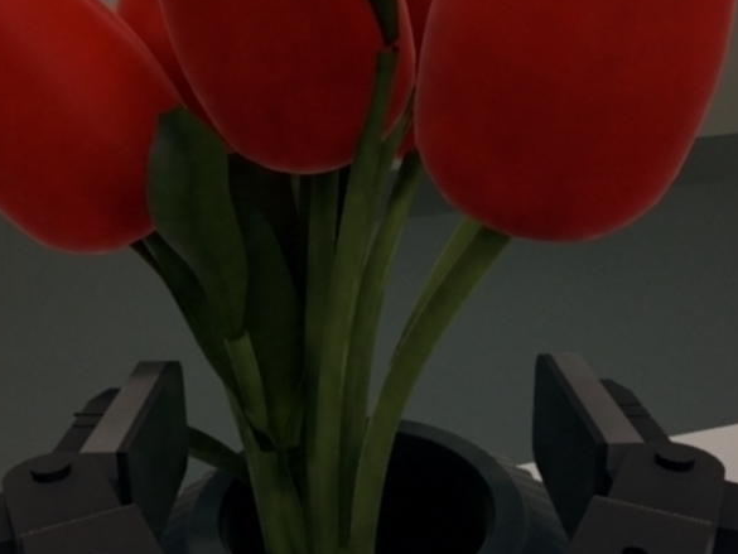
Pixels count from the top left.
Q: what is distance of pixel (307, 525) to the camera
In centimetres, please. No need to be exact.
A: Approximately 15 centimetres.
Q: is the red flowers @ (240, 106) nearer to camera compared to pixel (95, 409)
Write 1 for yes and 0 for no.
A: 1
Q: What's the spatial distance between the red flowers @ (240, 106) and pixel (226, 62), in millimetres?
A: Approximately 7 millimetres.
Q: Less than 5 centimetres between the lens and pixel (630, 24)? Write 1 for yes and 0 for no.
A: 0
